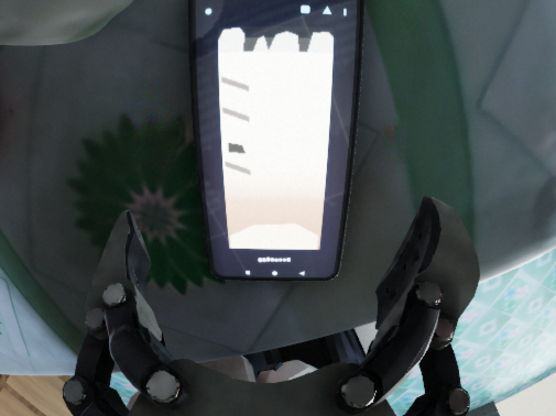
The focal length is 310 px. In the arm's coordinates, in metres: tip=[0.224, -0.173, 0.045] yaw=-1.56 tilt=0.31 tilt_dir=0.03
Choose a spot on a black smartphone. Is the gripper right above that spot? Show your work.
Black smartphone: at (280, 211)
Where the gripper would land: (271, 183)
Error right in the picture: about 0.005 m
Error up in the picture: about -0.015 m
Picture right, in the arm's axes = (cos(yaw), sin(yaw)) = (cos(-1.56), sin(-1.56)) = (0.011, -1.000)
Picture up, in the arm's axes = (-sin(yaw), cos(yaw)) = (1.000, 0.011)
Move = error right * picture right + error up * picture up = 0.005 * (0.011, -1.000) + (-0.015) * (1.000, 0.011) = (-0.015, -0.005) m
New position = tip + move = (0.224, -0.173) + (-0.015, -0.005) = (0.209, -0.178) m
Length of the move = sqrt((-0.015)^2 + (-0.005)^2) = 0.016 m
Lined up (within 0.02 m)? 0.016 < 0.02, so yes
